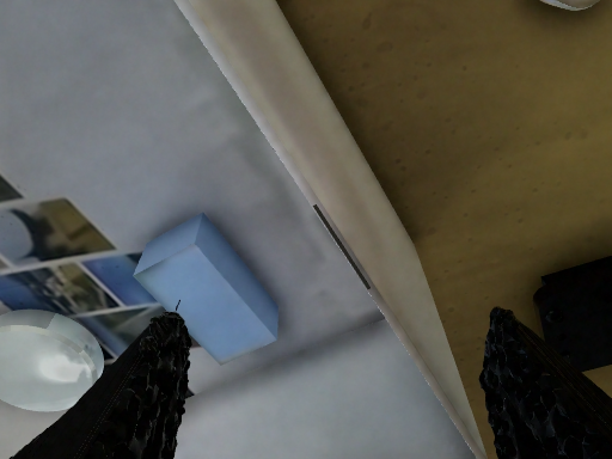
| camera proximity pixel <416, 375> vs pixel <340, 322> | pixel <416, 375> |
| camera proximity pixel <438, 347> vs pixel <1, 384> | pixel <438, 347> |
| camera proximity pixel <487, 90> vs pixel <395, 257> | pixel <395, 257> |
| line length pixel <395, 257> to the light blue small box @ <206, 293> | 8.6 cm |
